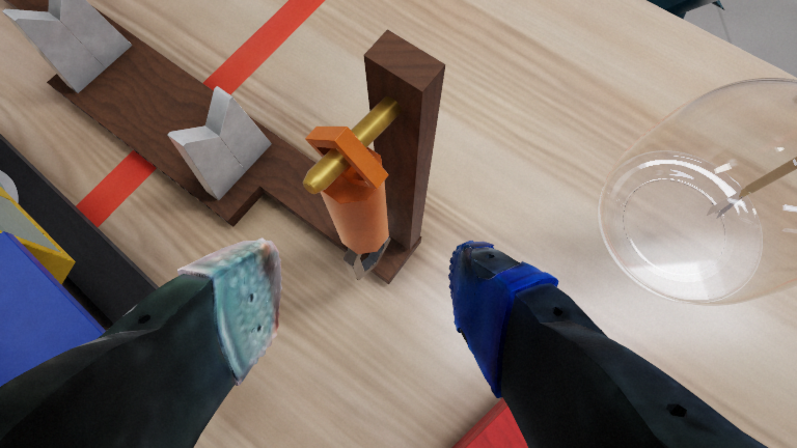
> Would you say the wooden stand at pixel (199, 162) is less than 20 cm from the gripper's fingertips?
Yes.
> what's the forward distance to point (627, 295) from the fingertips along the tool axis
Point (627, 295) is 8.4 cm ahead.
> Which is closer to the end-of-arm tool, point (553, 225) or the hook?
The hook is nearer.
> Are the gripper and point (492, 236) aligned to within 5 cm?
No.
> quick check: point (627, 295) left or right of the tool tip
Confirmed: right.
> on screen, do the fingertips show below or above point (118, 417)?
The fingertips appear above point (118, 417) in the image.
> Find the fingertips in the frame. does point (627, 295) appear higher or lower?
In the frame, point (627, 295) appears lower than the fingertips.
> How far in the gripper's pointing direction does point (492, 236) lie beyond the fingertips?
11.0 cm ahead.
